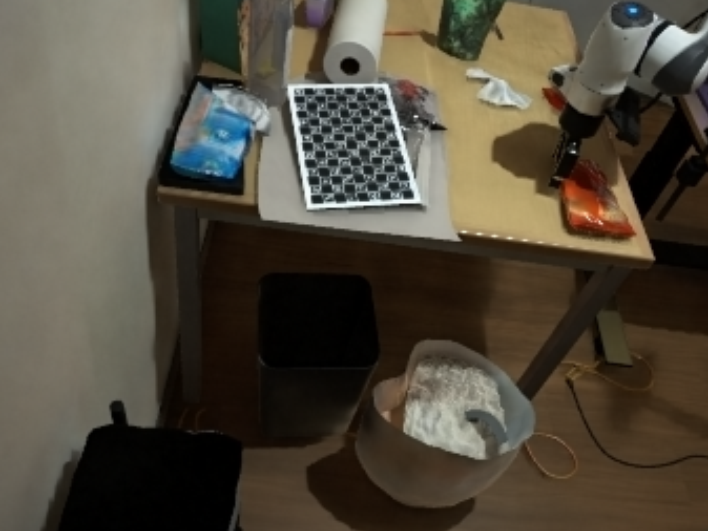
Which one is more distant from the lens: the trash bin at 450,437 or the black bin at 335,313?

the black bin

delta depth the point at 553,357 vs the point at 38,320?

0.72 metres

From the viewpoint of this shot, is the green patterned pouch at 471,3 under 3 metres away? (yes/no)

yes

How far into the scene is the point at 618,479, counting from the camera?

1.70 metres

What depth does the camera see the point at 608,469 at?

1.71 metres

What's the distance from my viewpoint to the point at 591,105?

1.11 metres

